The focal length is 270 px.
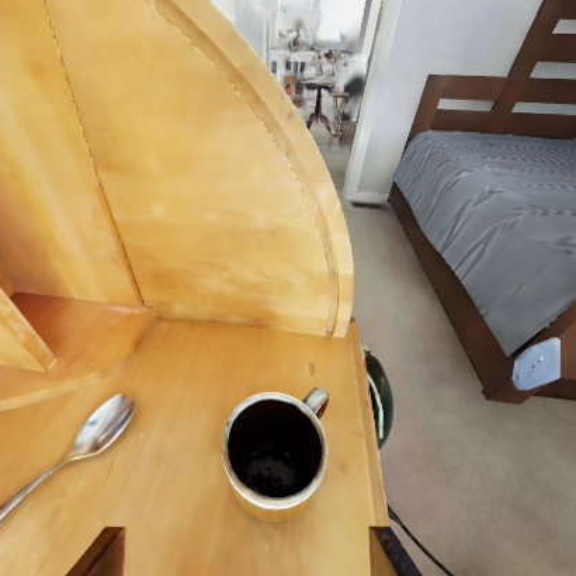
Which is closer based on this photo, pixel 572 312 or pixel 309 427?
pixel 309 427

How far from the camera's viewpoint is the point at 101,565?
75mm

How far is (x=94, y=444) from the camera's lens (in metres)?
0.243

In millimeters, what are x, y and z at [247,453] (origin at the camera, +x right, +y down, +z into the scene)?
(-40, 151, 244)

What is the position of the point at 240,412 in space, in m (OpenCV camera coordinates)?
(-0.039, 0.097, 0.206)

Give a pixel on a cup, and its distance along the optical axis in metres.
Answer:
(283, 478), 0.240 metres

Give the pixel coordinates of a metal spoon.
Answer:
(120,415)

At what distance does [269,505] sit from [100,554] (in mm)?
109

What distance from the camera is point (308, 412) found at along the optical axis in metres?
0.209

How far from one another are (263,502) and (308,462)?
0.080 meters

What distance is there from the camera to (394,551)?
85mm

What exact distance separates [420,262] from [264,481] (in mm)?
1887

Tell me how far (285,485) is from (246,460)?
0.131 feet

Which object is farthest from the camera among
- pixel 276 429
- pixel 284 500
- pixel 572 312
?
pixel 572 312

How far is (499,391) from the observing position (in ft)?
3.627

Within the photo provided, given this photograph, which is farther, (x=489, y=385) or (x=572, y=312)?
(x=489, y=385)

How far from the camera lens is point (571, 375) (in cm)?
103.1

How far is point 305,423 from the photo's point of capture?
0.219m

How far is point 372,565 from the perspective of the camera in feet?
0.306
